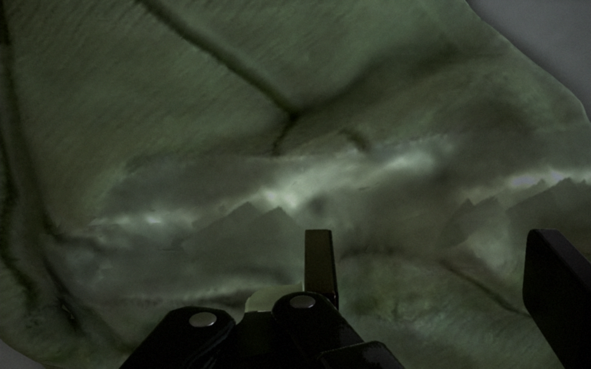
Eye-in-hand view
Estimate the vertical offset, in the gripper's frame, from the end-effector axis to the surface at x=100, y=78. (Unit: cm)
up by 3.5
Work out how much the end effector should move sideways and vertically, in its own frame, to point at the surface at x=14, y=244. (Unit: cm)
left by 13.7; down by 2.3
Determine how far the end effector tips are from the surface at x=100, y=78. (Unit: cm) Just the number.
12.8
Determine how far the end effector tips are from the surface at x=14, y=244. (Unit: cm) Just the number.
14.9
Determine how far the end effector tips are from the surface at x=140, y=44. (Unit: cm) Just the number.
11.7
